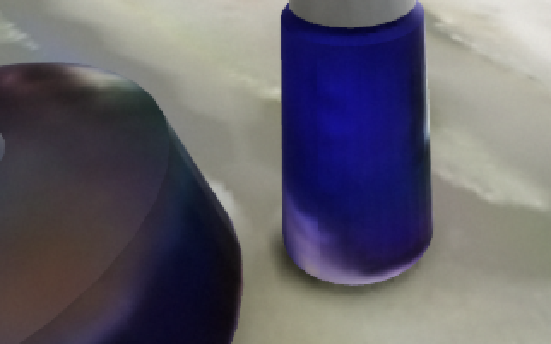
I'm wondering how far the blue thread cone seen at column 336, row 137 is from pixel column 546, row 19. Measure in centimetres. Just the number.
24.4
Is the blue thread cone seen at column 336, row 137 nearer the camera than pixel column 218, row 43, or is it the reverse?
blue thread cone seen at column 336, row 137
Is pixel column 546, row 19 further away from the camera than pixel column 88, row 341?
Yes.
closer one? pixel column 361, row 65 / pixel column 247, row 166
pixel column 361, row 65
